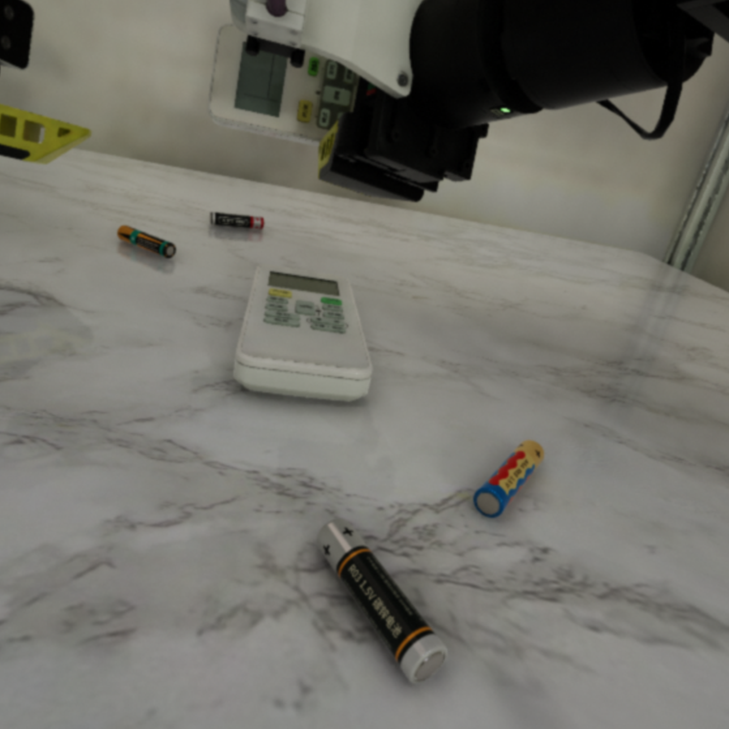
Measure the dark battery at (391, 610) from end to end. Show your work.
Real size ≈ 4.4 cm
Edge pixels: (330, 521), (434, 673)
Apparent size = √((434 − 330)² + (673 − 521)²) = 184 px
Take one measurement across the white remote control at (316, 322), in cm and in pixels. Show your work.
Real size ≈ 5.3 cm
Edge pixels: (245, 313), (361, 328)
Apparent size = √((361 − 245)² + (328 − 313)²) = 117 px
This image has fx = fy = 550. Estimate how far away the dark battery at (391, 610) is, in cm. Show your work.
Distance from the camera = focal length × real size / apparent size = 550 × 4.4 / 184 = 13.2 cm
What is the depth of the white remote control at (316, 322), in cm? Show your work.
Distance from the camera = focal length × real size / apparent size = 550 × 5.3 / 117 = 24.9 cm
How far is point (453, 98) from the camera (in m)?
0.232
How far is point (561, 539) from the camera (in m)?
0.175
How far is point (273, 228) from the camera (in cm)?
48.8
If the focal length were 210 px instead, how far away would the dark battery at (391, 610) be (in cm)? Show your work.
Distance from the camera = focal length × real size / apparent size = 210 × 4.4 / 184 = 5.0 cm
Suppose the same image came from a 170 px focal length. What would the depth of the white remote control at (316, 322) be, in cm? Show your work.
Distance from the camera = focal length × real size / apparent size = 170 × 5.3 / 117 = 7.7 cm
